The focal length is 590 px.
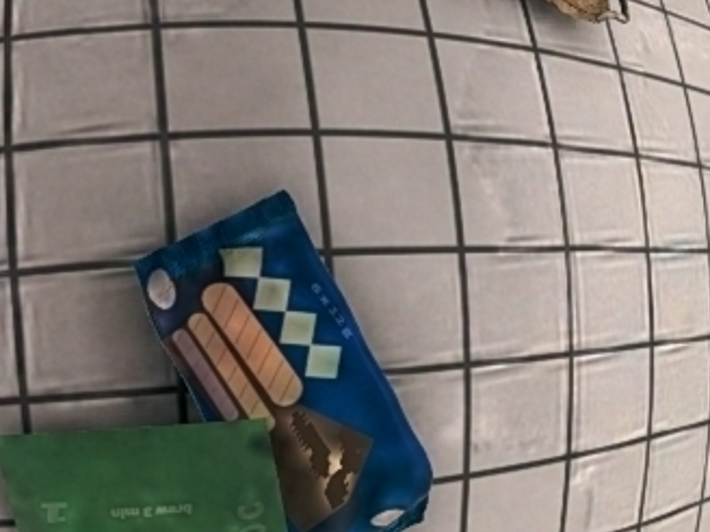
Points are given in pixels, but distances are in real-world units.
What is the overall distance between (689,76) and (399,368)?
20.8 cm

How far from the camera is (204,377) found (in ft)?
0.468

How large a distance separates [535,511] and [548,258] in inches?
3.54

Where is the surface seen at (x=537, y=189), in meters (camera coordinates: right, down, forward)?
(0.067, -0.028, 0.207)

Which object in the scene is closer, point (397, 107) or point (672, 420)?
point (397, 107)

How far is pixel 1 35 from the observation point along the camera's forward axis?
0.148 metres

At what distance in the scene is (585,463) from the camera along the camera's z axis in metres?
0.208

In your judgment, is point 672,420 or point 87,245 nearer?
point 87,245

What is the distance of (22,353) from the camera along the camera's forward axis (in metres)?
0.144

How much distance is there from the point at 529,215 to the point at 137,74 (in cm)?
13.7

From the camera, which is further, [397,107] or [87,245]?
[397,107]

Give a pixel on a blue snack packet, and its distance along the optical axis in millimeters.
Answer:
(275, 308), 150 millimeters

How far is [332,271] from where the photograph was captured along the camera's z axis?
6.97 inches

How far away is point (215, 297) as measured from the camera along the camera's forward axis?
14.5cm

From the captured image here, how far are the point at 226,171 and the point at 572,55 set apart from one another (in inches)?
5.91

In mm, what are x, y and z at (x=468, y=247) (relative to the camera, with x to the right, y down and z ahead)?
(38, -7, 194)

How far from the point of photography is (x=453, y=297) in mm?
191

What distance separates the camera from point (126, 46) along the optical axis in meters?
0.162
